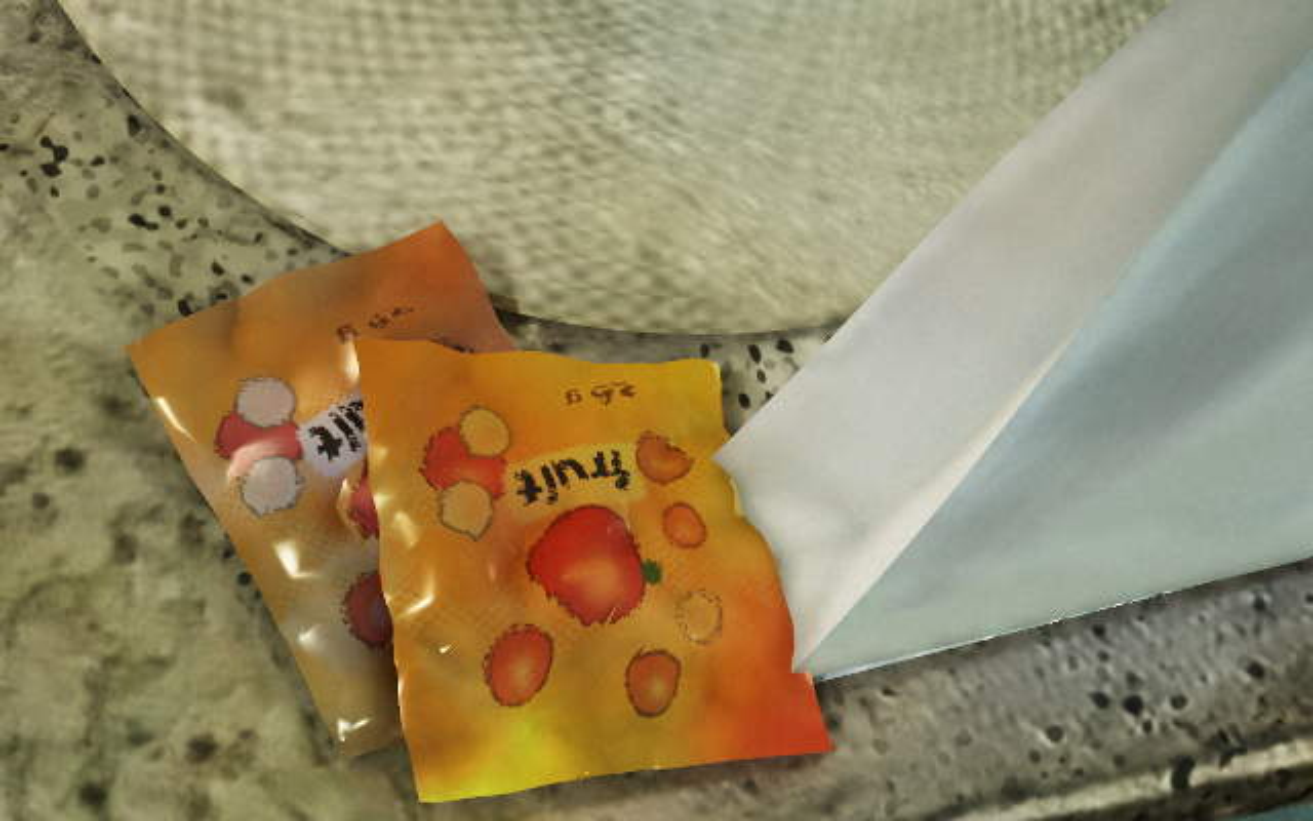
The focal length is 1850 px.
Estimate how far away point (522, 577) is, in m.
0.424
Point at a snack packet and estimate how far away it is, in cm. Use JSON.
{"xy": [630, 624], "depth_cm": 42.8}
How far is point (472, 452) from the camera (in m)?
0.433
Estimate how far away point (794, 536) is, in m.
0.452
